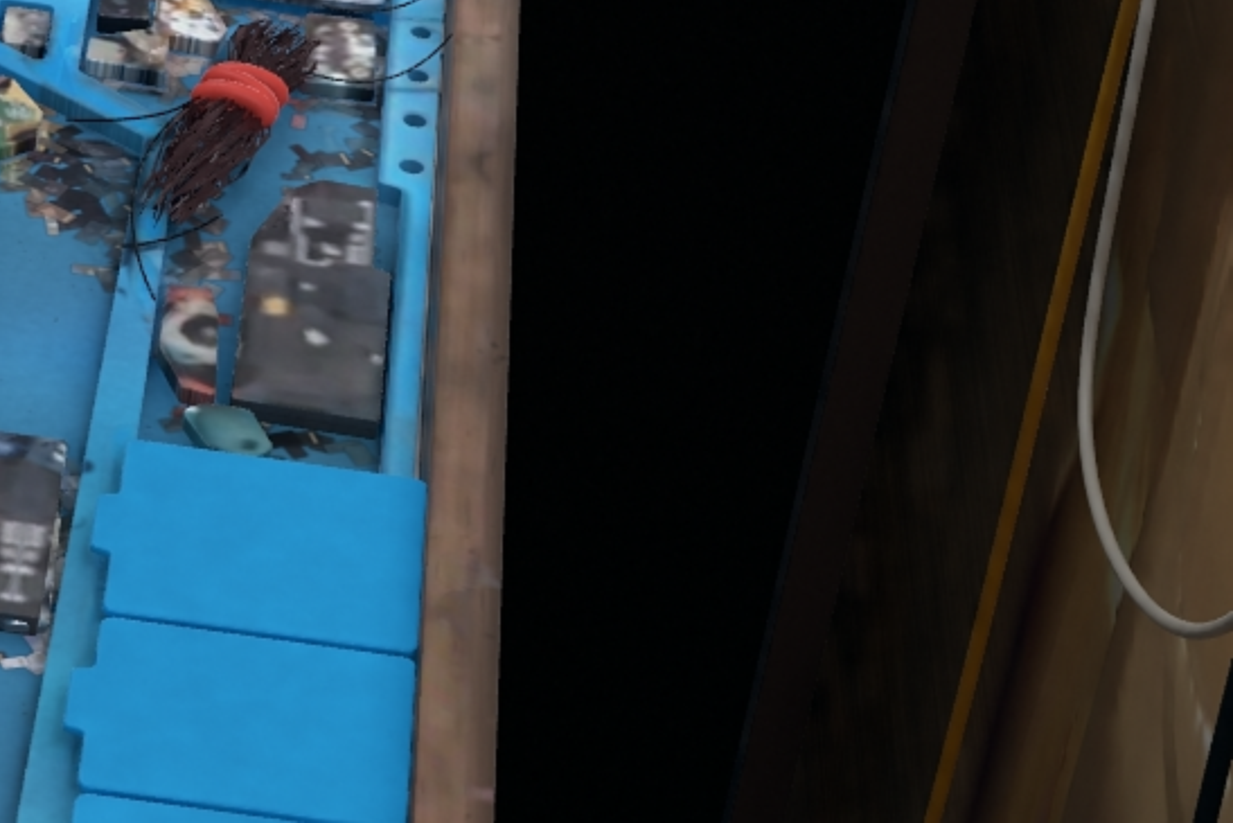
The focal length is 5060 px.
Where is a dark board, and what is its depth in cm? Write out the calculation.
Location: (323, 339)
Edge pixels: (243, 296), (387, 314)
Span in the image = √((387 - 243)² + (314 - 296)²) = 145 px
Physical span ≈ 2.6 cm
Depth = focal length × physical span / span in the image = 5060 × 2.6 / 145 = 90.7 cm
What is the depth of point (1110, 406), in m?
1.444
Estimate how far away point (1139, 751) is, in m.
1.351
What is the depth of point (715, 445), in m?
1.421
